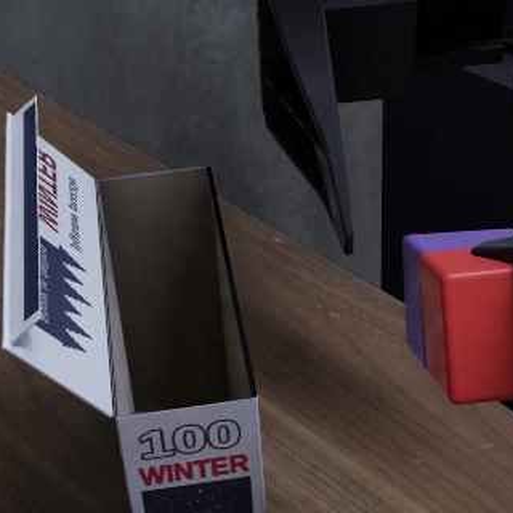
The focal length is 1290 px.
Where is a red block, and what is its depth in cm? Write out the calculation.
Location: (492, 323)
Opposite edges: (497, 261), (508, 400)
Size in the image = √((508 − 497)² + (400 − 261)²) = 139 px
Real size ≈ 4.2 cm
Depth = focal length × real size ÷ size in the image = 1290 × 4.2 ÷ 139 = 39.0 cm
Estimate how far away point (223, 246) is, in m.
0.54
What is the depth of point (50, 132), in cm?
89.7
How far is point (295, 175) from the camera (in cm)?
167.7
